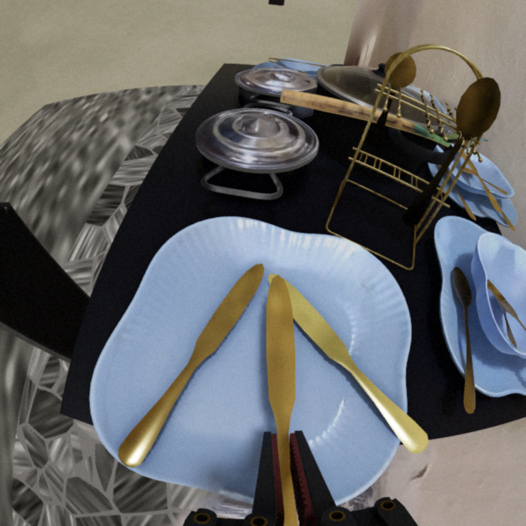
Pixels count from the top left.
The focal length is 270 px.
- Robot, how far forward along the gripper's pointing direction is the spatula seen at (338, 107) from your fingertips in meters?
= 0.082
- Lining up with the spatula seen at (338, 107) — what's the left/right and up/down move for the gripper in meters? Positive means right and down.
= (0.071, -0.294)
- From the tips of the fingers, how far is it to the gold knife seen at (407, 424) in meters?
= 0.109
